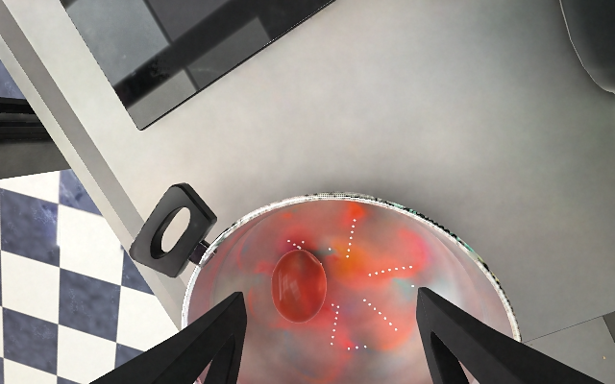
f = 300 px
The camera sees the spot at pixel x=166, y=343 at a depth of 7 cm.
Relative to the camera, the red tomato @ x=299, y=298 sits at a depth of 27 cm.
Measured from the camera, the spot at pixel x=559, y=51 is 27 cm away.
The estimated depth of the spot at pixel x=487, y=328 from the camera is 7 cm.
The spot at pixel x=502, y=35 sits 28 cm from the camera.
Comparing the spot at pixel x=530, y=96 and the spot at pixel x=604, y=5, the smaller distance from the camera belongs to the spot at pixel x=604, y=5.
